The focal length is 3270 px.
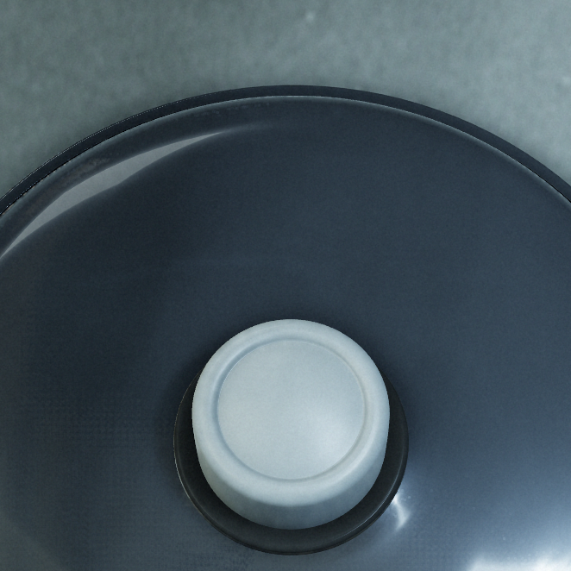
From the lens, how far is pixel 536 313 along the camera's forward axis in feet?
1.48

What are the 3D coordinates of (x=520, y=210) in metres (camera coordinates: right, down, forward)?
(0.033, -0.011, 0.459)

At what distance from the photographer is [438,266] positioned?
0.46 metres

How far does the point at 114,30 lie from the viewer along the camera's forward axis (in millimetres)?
484

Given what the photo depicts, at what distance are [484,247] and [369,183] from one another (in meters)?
0.02

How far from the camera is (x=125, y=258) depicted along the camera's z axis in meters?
0.46

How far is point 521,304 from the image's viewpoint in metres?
0.45

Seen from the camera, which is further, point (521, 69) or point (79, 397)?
point (521, 69)

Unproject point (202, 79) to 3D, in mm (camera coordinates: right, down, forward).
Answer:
(-12, -30, 481)

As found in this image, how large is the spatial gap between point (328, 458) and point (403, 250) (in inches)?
1.56

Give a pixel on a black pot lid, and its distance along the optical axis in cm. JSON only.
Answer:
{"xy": [426, 566], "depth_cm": 43.9}

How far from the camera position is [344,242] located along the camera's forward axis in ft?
1.50

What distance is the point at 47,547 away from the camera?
0.44 metres

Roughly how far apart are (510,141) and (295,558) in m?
0.08

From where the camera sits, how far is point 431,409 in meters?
0.45

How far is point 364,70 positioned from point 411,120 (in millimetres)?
18
